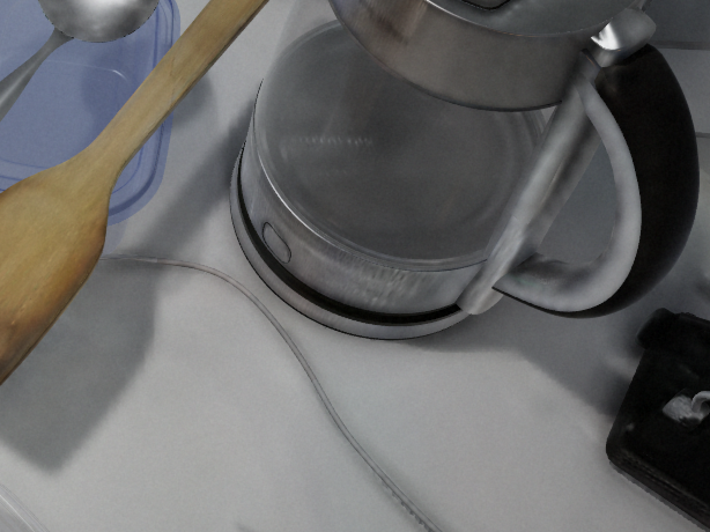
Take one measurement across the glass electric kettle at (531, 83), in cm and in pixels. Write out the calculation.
Physical size ≈ 17.1 cm
Opposite edges: (287, 16), (694, 129)
Size in pixels = sqrt((694 - 287)^2 + (129 - 16)^2) = 422 px
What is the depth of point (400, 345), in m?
0.635
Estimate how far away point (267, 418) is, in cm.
60.6
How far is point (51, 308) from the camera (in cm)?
53.0
